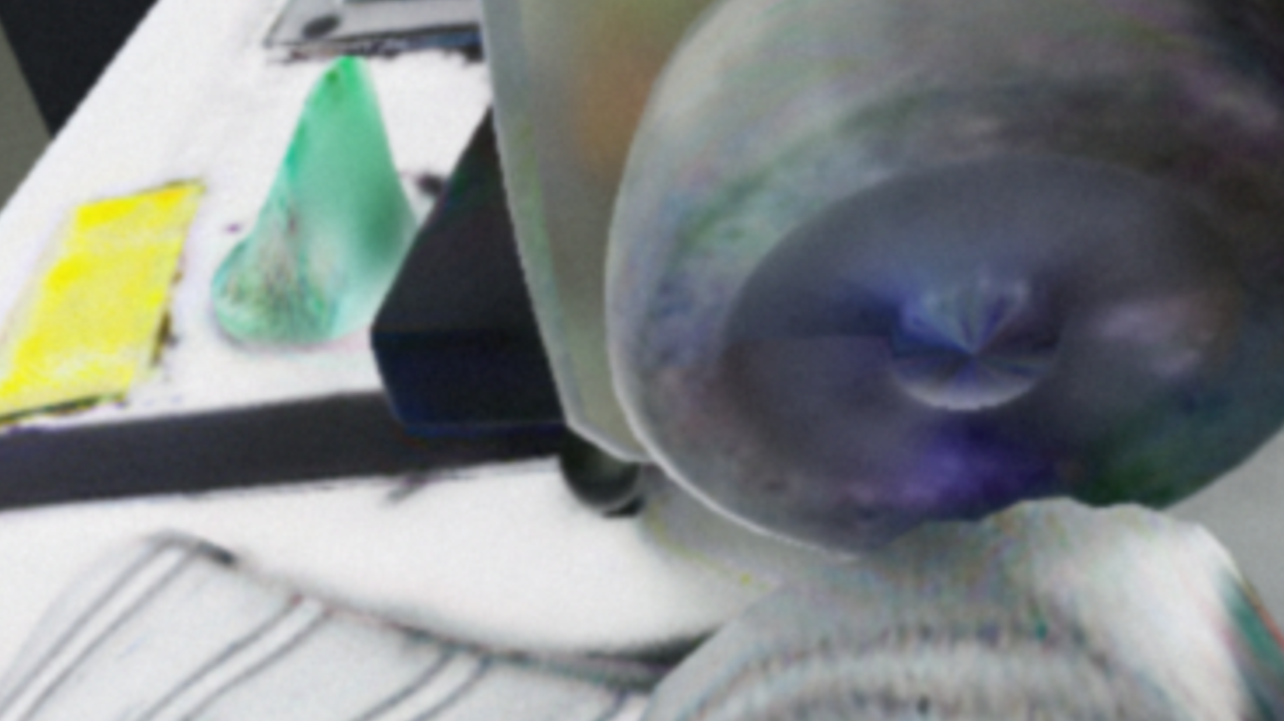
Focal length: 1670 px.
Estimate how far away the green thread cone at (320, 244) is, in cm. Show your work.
True span: about 4.1 cm
Endpoints: (267, 345), (384, 123)
Apparent span = sqrt((384 - 267)^2 + (345 - 123)^2) = 251 px
Depth = focal length * true span / apparent span = 1670 * 4.1 / 251 = 27.3 cm
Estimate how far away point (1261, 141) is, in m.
0.14
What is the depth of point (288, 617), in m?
0.22
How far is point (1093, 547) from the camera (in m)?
0.13
